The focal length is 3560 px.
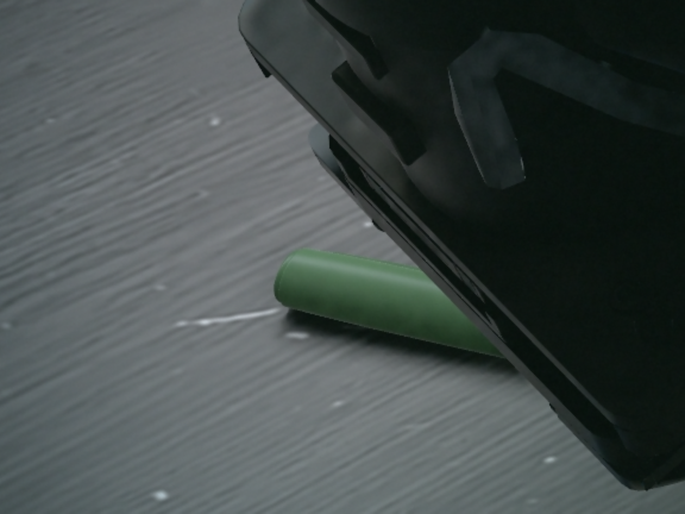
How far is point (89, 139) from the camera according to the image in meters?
0.751

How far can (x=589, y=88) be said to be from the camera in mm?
434

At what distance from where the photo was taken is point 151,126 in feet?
2.476

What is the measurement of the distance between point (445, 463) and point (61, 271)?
9.3 centimetres

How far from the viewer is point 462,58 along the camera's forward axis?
434 millimetres

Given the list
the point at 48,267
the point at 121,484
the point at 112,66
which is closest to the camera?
the point at 121,484

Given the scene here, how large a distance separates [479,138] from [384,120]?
0.219 feet

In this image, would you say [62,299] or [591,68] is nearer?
[591,68]

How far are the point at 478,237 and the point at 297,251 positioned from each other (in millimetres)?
183

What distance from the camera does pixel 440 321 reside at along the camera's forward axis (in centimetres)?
69.8

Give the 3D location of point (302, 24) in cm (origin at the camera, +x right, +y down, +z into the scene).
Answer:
(-0.6, -3.6, 55.3)

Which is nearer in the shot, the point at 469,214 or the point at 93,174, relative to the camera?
the point at 469,214

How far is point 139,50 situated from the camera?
2.542 ft

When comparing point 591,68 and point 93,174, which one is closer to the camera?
point 591,68

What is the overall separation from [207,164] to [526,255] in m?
0.232

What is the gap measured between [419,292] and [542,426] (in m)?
0.036

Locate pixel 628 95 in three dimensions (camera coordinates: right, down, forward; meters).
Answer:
(0.035, -0.020, 0.433)

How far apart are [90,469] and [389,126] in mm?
194

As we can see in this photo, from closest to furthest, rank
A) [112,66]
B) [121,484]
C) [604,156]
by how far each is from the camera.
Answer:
[604,156]
[121,484]
[112,66]

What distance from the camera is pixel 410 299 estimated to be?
2.292ft

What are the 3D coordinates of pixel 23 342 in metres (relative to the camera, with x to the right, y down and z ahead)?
(-0.063, 0.017, 0.703)

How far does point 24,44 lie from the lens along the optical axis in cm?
77.5

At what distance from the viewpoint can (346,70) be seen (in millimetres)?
506
